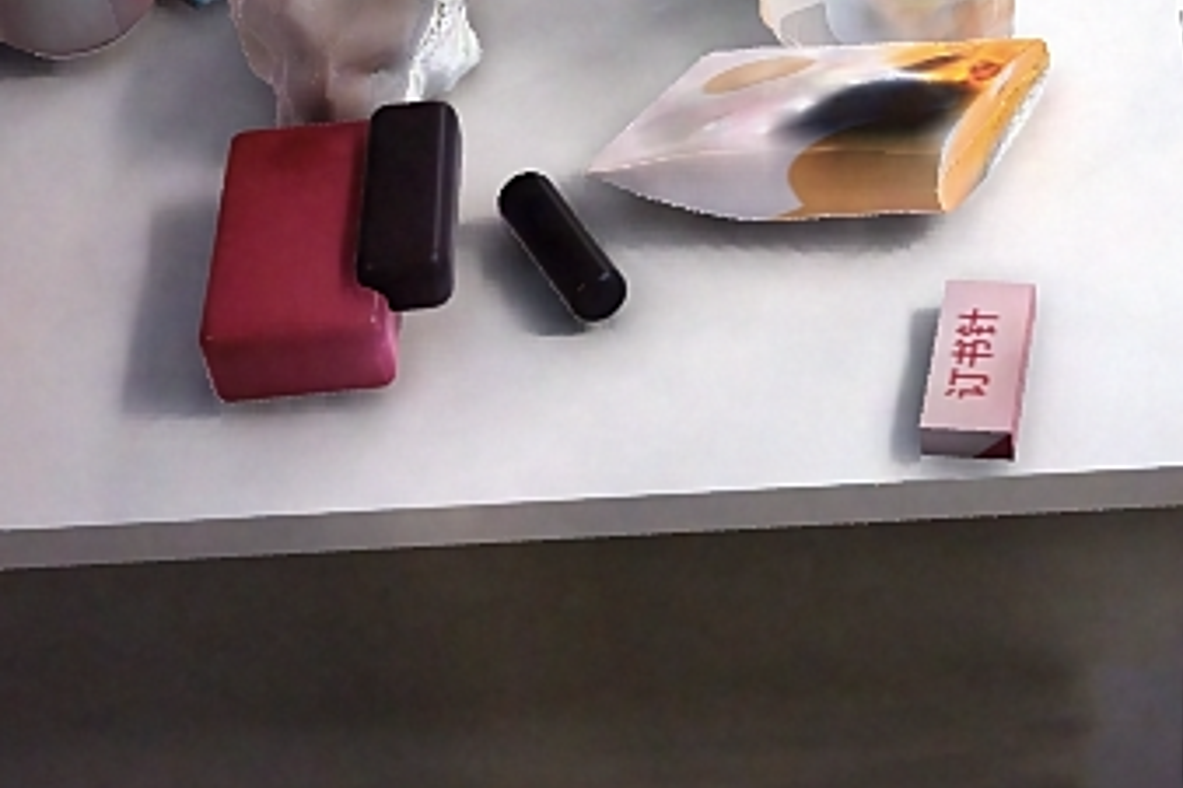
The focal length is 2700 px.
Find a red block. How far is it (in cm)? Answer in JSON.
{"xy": [365, 190], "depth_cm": 92.6}
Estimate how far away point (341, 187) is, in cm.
94.1
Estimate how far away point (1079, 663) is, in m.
0.934
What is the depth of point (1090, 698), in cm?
94.6
